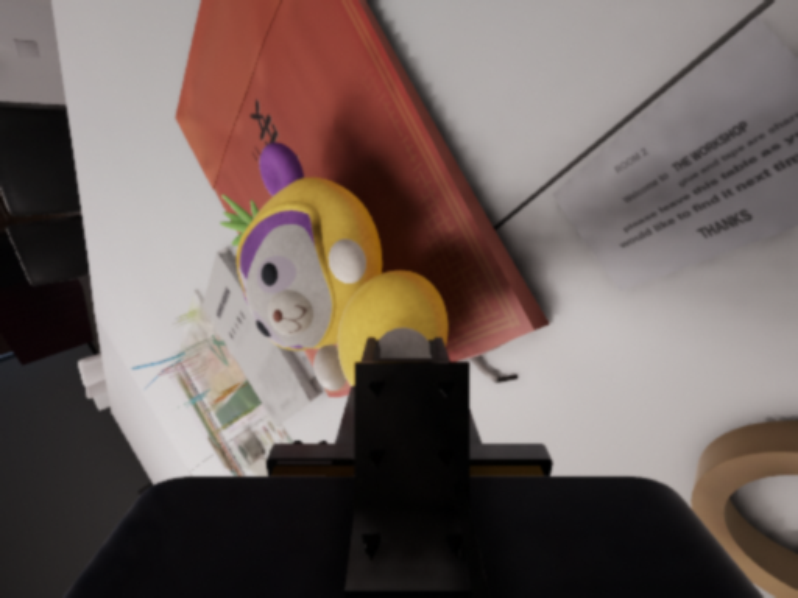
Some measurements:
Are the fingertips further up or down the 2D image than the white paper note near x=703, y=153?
down
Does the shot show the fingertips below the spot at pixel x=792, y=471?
no
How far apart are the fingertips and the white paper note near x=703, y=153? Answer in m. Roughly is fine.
0.17 m
